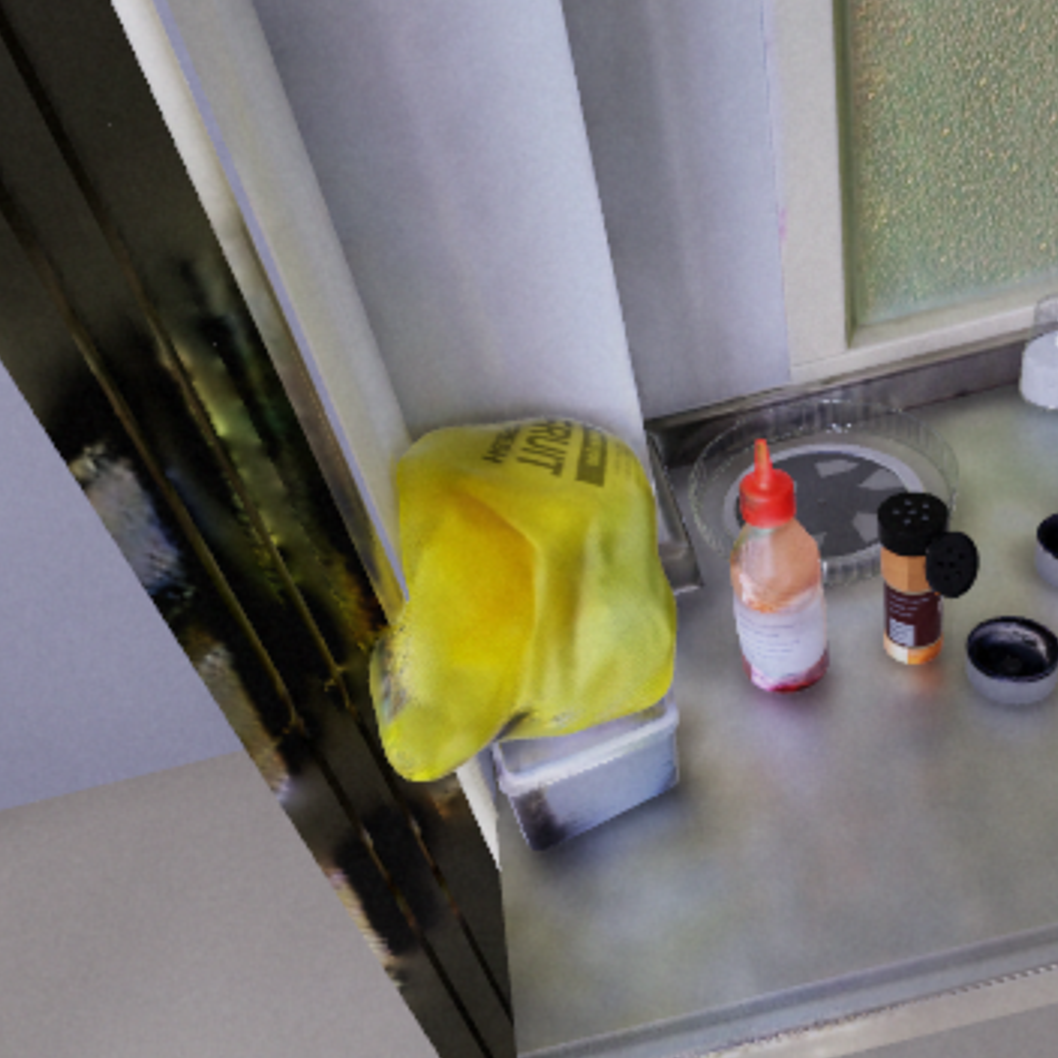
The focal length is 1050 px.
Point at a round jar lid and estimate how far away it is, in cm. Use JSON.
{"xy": [1029, 647], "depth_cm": 66.2}
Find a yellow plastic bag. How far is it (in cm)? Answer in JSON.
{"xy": [563, 599], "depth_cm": 55.9}
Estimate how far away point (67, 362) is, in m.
0.42
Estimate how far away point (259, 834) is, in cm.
163.9
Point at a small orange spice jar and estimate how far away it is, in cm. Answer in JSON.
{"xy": [918, 620], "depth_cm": 65.1}
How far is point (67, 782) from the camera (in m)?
1.77
